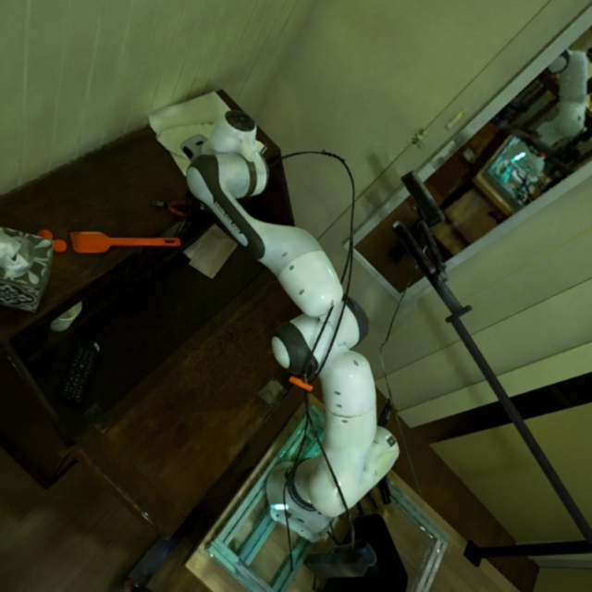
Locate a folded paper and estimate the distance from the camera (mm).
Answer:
[209,252], 1685 mm

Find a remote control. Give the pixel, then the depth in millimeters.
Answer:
(78, 388), 1304 millimeters

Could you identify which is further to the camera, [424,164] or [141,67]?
[424,164]

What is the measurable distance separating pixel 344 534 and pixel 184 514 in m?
0.479

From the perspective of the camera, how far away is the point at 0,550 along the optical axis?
69.23 inches

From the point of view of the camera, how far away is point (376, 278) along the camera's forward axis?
2293 millimetres

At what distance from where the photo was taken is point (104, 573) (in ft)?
6.130

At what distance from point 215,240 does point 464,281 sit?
1.002 meters

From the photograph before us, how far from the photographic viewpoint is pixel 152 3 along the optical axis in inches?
43.08

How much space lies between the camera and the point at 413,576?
5.081ft

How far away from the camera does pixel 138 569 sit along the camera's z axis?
188.1 centimetres

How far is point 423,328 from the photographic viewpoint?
2336mm

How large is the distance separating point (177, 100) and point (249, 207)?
0.446 meters

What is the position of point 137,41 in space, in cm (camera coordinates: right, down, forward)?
(-35.4, -56.8, 115.8)

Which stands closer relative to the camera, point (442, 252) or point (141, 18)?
point (141, 18)

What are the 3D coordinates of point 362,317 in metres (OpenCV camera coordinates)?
(0.138, 0.045, 1.082)

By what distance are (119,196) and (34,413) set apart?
568mm

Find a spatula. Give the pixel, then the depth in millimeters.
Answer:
(77, 238), 1214 millimeters

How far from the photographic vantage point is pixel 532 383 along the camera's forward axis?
6.906 ft

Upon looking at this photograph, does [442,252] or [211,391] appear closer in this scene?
[211,391]
